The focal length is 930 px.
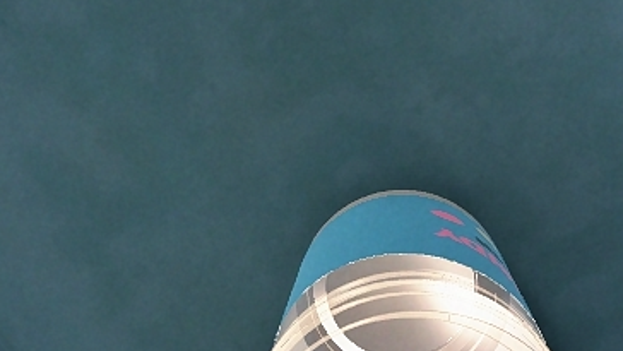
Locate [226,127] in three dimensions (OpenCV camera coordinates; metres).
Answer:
(-0.022, -0.012, 0.244)

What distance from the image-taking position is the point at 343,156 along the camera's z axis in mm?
243

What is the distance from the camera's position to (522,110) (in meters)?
0.24

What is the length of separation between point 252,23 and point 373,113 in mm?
38

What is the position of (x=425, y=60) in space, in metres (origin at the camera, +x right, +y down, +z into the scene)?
(0.029, -0.029, 0.238)

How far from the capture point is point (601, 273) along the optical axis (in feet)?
0.80

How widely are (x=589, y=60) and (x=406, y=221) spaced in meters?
0.07

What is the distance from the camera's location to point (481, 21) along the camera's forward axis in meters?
0.23

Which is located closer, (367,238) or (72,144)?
(367,238)

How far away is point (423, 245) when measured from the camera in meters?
0.17

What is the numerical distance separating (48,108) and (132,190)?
0.03m

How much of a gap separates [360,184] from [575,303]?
66 mm

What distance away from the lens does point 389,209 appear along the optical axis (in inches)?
8.36

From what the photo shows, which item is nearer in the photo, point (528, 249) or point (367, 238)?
point (367, 238)

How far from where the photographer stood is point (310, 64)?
24.0cm

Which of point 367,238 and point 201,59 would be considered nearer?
point 367,238

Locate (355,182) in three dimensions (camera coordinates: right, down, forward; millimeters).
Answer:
(11, 2, 244)

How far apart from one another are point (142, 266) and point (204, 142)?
0.04 meters

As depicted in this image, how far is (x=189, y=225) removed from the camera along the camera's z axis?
0.25m

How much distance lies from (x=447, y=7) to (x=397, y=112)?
0.03 meters

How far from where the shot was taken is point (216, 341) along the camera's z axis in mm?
253
